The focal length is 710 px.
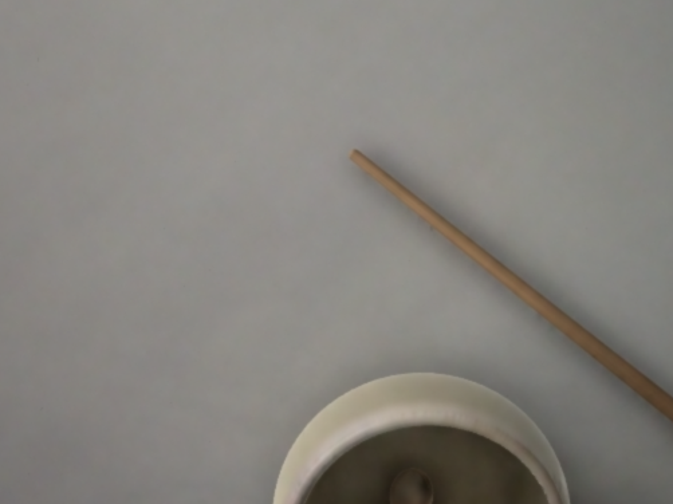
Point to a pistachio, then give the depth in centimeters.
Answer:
(417,484), 19.5 centimeters

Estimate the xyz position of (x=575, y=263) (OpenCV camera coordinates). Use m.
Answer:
(0.075, 0.004, 0.215)

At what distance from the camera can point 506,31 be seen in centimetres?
22.5

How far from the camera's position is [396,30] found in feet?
0.745

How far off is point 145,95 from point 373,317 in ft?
0.345

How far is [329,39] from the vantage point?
22.9 centimetres

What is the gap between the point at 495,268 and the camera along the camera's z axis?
21.2 centimetres

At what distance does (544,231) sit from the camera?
8.54 inches

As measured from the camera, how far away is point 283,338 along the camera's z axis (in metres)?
0.220

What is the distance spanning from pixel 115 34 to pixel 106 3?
0.53 inches

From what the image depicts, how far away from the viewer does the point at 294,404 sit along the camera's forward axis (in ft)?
0.713

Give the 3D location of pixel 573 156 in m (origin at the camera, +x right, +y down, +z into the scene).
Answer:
(0.076, -0.030, 0.219)

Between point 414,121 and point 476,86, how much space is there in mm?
23

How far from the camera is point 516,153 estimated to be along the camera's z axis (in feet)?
0.722

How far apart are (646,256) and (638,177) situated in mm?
26
